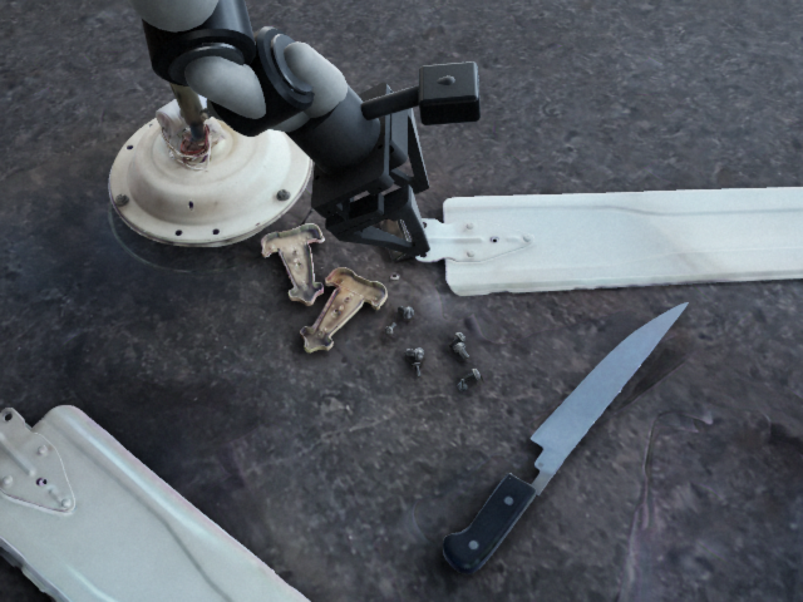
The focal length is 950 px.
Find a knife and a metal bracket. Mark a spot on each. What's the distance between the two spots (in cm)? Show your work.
Knife: at (586, 399), depth ≈ 77.9 cm
Metal bracket: at (282, 243), depth ≈ 90.1 cm
Gap across the image ≈ 29.5 cm
Depth gap = 90.1 - 77.9 = 12.2 cm
Total distance = sqrt(gap across the image^2 + depth gap^2) = sqrt(29.5^2 + 12.2^2) = 31.9 cm
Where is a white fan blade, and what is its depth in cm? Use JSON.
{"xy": [676, 255], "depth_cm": 86.5}
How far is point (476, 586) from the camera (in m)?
0.695
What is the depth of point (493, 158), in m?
0.961
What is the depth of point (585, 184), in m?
0.932
